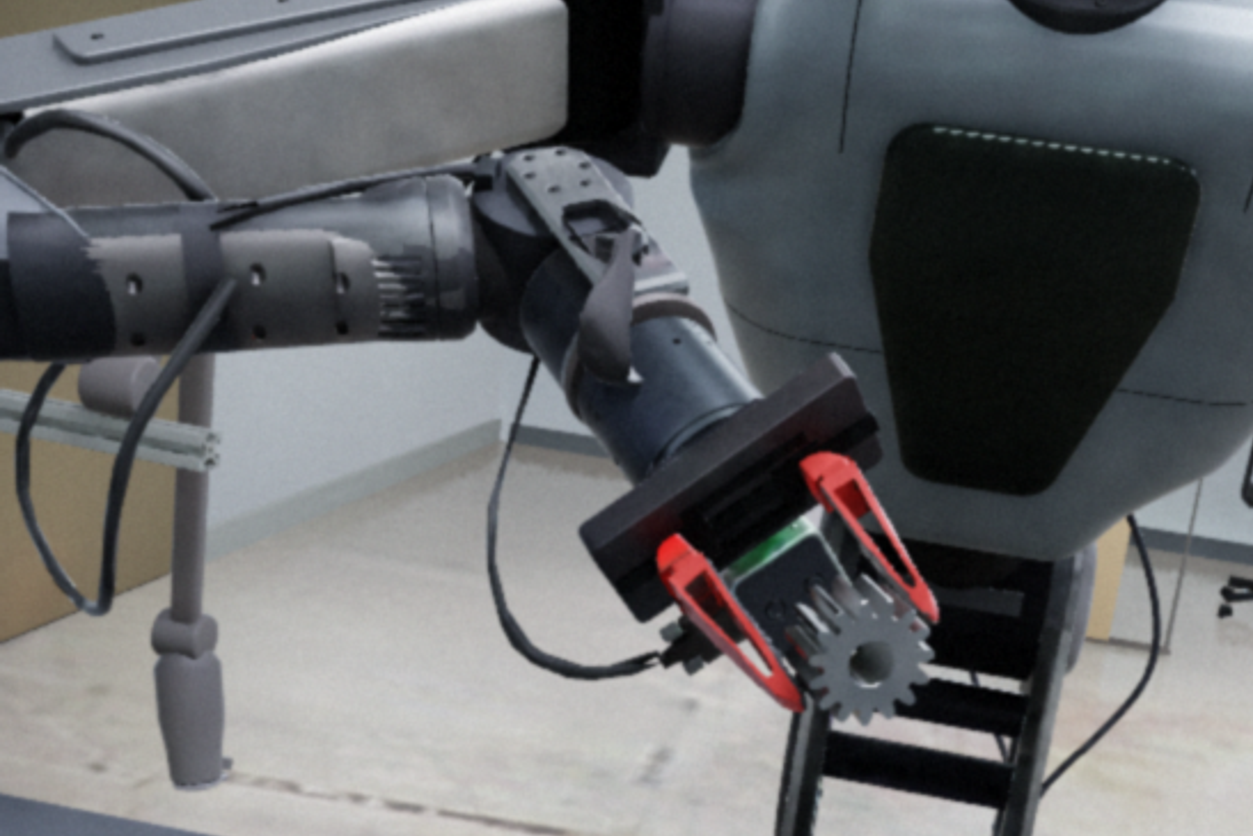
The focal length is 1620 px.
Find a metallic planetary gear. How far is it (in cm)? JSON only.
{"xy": [821, 672], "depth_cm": 50.5}
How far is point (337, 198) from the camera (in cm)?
61.6
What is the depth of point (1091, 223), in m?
0.78
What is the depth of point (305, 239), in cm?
60.5
